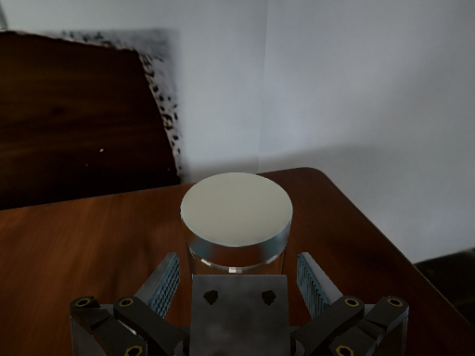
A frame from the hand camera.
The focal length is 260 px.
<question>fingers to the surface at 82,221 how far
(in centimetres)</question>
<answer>22.8 centimetres.</answer>
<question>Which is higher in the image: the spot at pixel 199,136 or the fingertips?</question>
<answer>The spot at pixel 199,136.</answer>
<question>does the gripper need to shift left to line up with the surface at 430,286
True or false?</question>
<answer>False.</answer>
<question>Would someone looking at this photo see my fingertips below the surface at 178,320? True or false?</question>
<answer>False.</answer>
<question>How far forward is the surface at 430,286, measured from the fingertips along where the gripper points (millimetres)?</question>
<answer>43 millimetres.</answer>
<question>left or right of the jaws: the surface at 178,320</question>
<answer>Left.</answer>
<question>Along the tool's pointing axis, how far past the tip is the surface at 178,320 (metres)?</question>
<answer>0.012 metres.</answer>
